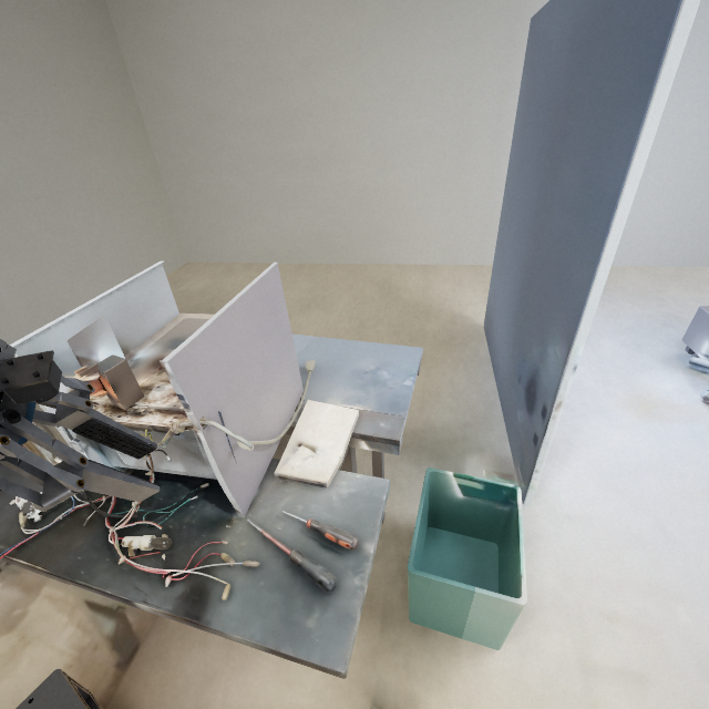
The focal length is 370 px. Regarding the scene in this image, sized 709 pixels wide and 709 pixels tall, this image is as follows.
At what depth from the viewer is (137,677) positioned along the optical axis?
3.556ft

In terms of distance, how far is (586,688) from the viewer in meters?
1.01

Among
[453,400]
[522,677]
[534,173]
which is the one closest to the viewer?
[522,677]

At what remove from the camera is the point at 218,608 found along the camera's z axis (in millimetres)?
509

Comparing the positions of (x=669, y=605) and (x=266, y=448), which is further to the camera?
(x=669, y=605)

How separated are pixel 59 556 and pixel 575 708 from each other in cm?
128.4

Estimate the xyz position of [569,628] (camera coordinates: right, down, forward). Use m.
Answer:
(0.658, 0.838, 1.125)

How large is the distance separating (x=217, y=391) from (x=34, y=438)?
0.30 meters

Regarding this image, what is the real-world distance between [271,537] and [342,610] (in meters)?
0.15

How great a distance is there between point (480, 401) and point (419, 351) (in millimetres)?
1142

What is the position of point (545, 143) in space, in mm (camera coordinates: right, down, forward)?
(741, -818, 1428)

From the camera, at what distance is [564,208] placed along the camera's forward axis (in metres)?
1.19

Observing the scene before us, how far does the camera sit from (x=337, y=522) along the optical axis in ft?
1.99

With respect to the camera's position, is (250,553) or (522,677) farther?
(522,677)

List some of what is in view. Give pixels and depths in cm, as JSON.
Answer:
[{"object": "cream rectangular panel", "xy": [311, 448], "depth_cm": 72.7}]

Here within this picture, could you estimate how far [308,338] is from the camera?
1117mm

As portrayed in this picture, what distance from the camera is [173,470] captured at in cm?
63.9

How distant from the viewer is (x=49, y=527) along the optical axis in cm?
62.8
